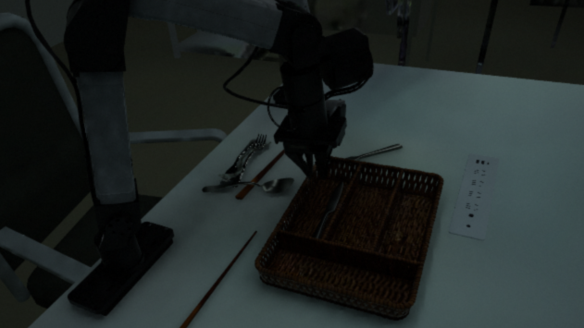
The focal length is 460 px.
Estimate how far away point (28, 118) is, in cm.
117.4
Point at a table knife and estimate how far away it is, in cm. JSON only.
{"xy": [329, 207], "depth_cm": 85.8}
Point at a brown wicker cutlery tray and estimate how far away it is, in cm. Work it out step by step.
Pixel: (358, 243)
Edge pixels: (283, 215), (427, 250)
Size in pixels = sqrt((427 - 283)^2 + (250 - 215)^2) = 148 px
Actual size ≈ 24.7 cm
Distance from the camera = focal length * actual size / size in pixels = 460 * 24.7 / 148 = 76.8 cm
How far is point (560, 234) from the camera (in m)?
0.769
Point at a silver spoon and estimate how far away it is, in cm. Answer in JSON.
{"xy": [277, 184], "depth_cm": 93.1}
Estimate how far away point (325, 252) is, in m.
0.751
